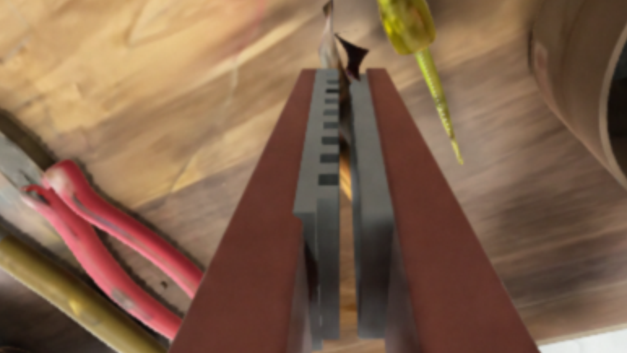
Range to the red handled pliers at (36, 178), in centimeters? 21.3
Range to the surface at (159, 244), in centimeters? 23.0
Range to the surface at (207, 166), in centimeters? 20.3
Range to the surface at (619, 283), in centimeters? 19.7
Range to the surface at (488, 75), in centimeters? 14.9
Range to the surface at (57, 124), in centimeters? 20.6
